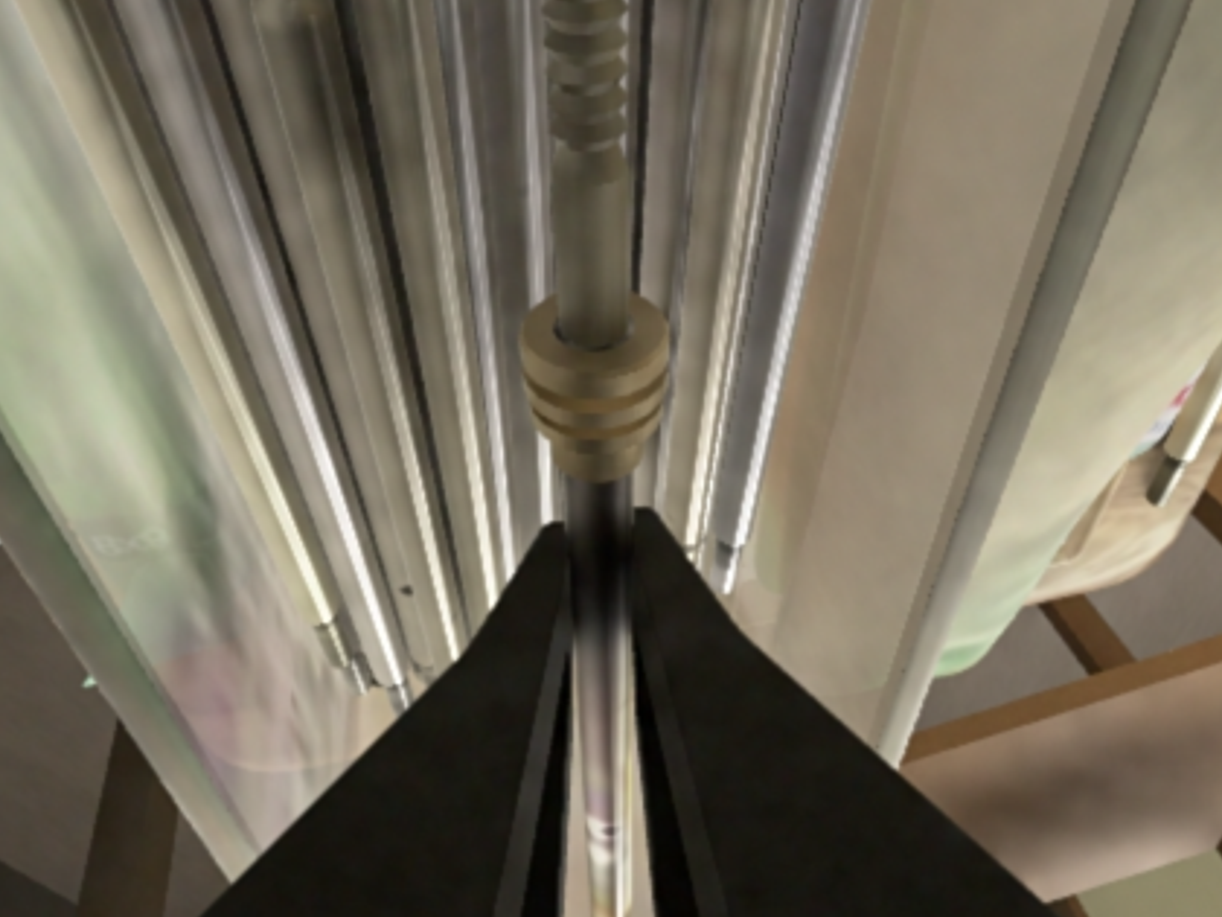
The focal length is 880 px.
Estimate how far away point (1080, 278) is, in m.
0.090
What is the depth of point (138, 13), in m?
0.087
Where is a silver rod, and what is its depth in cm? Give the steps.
Position in the image: (586, 336)
Edges: (520, 374), (669, 374)
Span in pixels = 669 − 520 = 149 px
Real span ≈ 1.5 cm
Distance from the camera = focal length × real span ÷ span in pixels = 880 × 1.5 ÷ 149 = 8.9 cm
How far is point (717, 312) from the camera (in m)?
0.123
